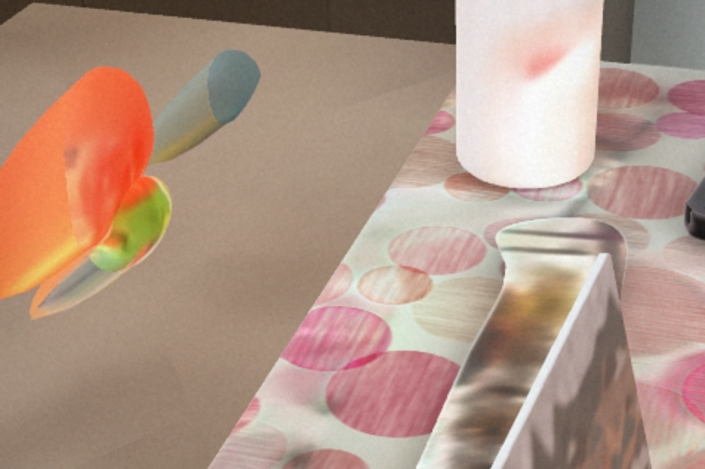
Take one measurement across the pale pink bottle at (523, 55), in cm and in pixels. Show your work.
Real span ≈ 7.0 cm
Endpoints: (456, 55), (599, 55)
Span in pixels = 599 − 456 = 143 px
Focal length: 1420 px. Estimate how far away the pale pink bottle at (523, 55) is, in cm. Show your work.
Distance from the camera = focal length × real span ÷ span in pixels = 1420 × 7.0 ÷ 143 = 69.5 cm
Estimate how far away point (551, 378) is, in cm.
35.7
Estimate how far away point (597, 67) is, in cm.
69.5
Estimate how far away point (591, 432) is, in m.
0.38
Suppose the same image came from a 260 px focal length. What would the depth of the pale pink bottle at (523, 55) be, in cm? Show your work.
Distance from the camera = focal length × real span ÷ span in pixels = 260 × 7.0 ÷ 143 = 12.7 cm
